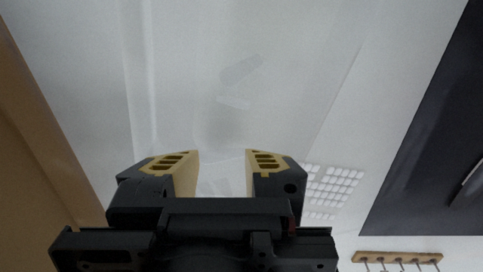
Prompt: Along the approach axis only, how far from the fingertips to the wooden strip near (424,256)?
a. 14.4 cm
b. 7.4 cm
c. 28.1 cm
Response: b

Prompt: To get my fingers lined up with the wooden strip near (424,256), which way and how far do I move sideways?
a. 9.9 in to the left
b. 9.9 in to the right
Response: b

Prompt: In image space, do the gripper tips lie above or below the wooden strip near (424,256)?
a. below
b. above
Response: b

